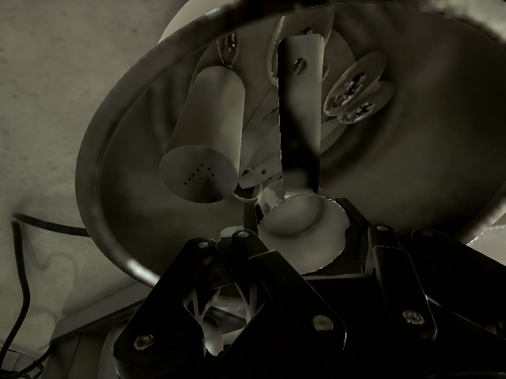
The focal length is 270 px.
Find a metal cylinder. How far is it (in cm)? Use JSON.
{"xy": [199, 135], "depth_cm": 10.3}
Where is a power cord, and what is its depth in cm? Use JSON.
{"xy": [13, 218], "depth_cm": 21.9}
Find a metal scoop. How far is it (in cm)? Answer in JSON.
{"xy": [306, 238], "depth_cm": 17.9}
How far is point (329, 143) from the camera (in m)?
0.207
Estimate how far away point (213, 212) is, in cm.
20.2
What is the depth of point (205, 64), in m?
0.157
